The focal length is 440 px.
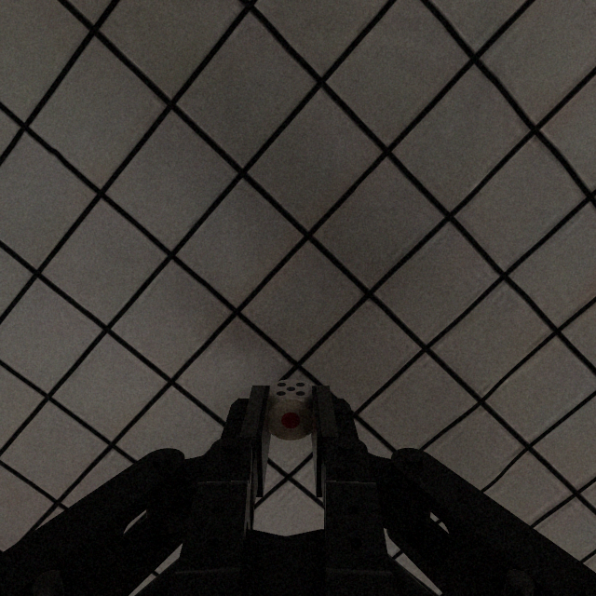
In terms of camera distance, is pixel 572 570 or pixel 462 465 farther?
pixel 462 465

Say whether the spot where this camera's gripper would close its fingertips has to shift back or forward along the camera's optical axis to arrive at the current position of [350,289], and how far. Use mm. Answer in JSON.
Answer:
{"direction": "forward", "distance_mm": 32}

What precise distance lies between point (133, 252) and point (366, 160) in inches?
4.23

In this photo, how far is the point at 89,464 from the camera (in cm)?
22.1

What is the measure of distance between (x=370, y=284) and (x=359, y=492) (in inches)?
4.29

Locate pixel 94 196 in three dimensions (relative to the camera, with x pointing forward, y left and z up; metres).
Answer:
(0.185, 0.086, 0.043)

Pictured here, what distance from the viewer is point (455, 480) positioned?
113 millimetres

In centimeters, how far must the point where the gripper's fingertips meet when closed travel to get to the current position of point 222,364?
5.4

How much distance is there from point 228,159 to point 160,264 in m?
0.054

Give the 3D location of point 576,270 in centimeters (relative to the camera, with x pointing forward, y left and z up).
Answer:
(19.4, -12.3, 1.2)

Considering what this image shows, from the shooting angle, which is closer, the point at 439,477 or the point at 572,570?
the point at 572,570

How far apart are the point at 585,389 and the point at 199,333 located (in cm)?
18.4

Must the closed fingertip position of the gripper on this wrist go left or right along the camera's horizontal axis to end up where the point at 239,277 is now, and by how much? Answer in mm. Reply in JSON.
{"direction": "left", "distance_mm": 23}

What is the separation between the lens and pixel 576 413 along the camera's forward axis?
213mm

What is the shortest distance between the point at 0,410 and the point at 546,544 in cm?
23.0

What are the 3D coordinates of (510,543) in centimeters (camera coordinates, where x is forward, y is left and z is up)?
(9.4, -4.5, -5.2)

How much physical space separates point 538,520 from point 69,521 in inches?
9.00

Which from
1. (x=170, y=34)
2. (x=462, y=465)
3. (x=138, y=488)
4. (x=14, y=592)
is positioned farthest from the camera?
(x=462, y=465)

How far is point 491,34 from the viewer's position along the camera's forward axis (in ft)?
0.556

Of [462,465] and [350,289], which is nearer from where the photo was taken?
[350,289]

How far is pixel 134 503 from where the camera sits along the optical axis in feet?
0.347

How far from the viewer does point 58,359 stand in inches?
8.09

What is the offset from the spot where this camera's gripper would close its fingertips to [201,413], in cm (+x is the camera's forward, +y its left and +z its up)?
(4.8, 4.4, -1.1)

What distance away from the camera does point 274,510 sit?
0.228 meters

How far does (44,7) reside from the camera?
166 millimetres

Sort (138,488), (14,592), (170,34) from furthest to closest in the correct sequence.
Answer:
1. (170,34)
2. (138,488)
3. (14,592)

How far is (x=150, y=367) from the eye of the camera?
20.7cm
